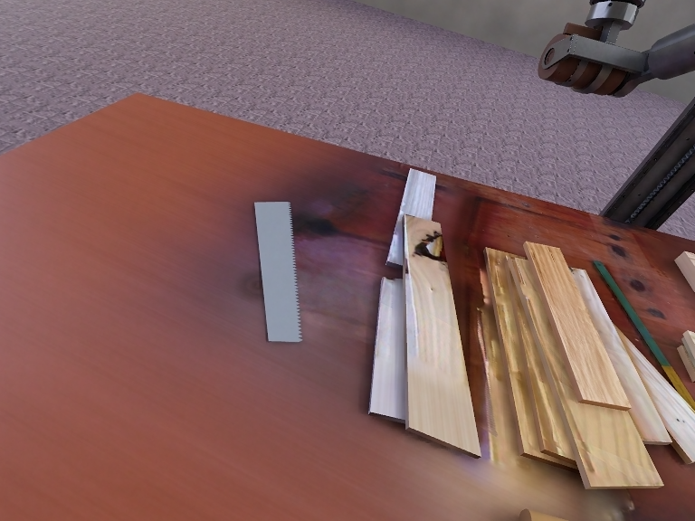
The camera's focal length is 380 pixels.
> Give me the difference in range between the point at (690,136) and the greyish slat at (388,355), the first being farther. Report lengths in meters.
0.618 m
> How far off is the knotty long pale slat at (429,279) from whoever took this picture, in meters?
0.418 m
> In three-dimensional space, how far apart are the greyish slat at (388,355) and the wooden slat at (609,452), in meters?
0.189 m
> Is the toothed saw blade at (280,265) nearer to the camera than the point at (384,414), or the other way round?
the point at (384,414)
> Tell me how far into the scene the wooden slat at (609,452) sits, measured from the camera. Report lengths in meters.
0.306 m
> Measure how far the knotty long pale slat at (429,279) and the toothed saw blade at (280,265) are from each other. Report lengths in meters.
0.162 m
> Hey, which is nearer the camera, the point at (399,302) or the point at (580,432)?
the point at (580,432)
